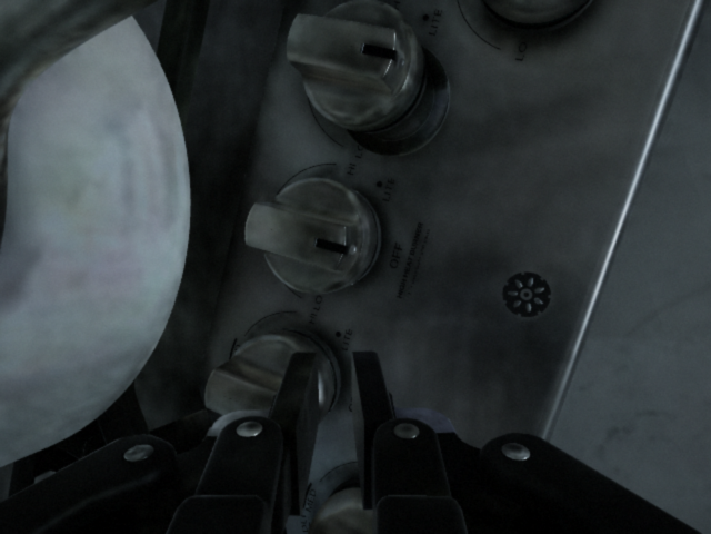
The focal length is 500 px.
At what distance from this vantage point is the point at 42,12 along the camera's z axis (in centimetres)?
6.5

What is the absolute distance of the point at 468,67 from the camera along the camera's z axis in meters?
0.181

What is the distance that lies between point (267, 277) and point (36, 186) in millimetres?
107

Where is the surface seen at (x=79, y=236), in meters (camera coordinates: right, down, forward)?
(-0.070, -0.008, 0.126)

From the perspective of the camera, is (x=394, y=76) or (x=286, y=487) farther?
(x=394, y=76)

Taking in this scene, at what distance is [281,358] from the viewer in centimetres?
18.8

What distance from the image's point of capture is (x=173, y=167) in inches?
6.15

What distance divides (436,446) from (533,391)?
0.359 ft

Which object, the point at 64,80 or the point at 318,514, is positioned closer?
the point at 64,80

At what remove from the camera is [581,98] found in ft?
0.562

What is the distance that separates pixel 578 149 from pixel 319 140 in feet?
0.315

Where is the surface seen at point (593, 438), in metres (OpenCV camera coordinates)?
(0.088, 0.063, 0.185)

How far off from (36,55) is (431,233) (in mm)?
141

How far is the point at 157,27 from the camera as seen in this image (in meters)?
0.272

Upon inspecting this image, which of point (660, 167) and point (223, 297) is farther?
point (223, 297)

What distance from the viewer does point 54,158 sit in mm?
118

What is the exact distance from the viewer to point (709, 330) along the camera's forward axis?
16.9 cm
